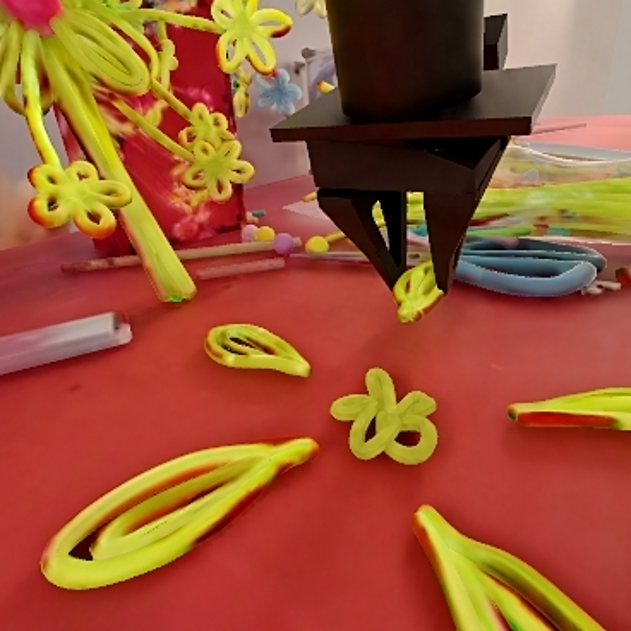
The white pink rectangular block located at (14, 355) — depth? Answer in a sentence. -> That's 21.5 cm.
Work out which of the yellow loop petal located at (415, 304) and the blue handled scissors located at (546, 259) is closer to the camera. Answer in a sentence. -> The yellow loop petal is closer.
Which of the large yellow flower located at (42, 18) and the point at (383, 419) is the camera farther from? Answer in a sentence. -> It would be the large yellow flower located at (42, 18).
If I'm looking through this camera, how far away is the point at (535, 246)? Tell me briefly. -> Approximately 30.3 cm.
Which is the far one, the point at (467, 594) or the point at (528, 283)? Answer in a sentence. -> The point at (528, 283) lies farther out.
How far is the yellow loop petal located at (415, 304) located from the large yellow flower located at (42, 18)? Tell me briefly. -> Roughly 25.4 cm.
